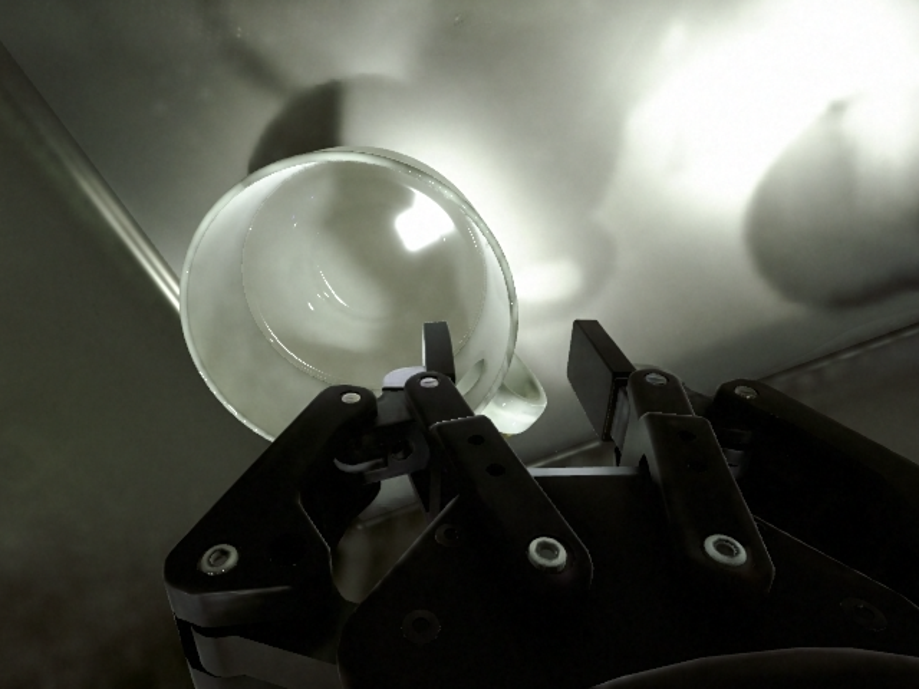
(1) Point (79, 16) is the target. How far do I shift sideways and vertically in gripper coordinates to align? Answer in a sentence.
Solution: Move the gripper 15.7 centimeters to the left and 10.2 centimeters up.
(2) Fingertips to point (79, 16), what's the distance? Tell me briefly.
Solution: 20.6 centimeters.
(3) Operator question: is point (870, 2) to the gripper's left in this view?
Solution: No
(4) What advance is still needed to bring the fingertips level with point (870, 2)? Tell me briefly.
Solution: Approx. 7.2 centimeters.
